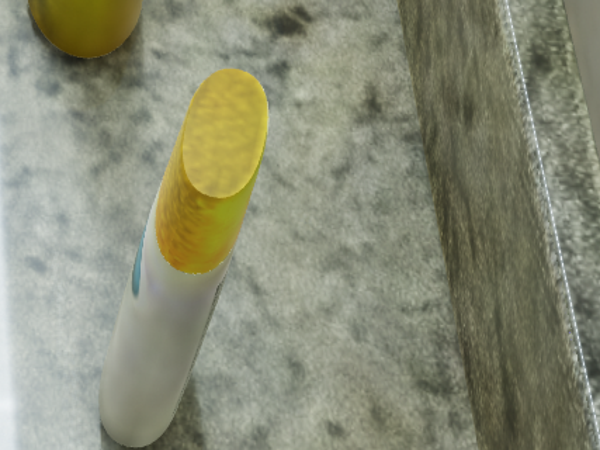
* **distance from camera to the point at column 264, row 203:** 57.3 cm
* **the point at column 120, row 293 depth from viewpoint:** 55.2 cm
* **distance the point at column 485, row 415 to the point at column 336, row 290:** 5.4 cm
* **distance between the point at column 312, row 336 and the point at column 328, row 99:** 7.5 cm
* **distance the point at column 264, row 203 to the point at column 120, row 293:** 4.9 cm
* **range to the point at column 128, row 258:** 55.7 cm
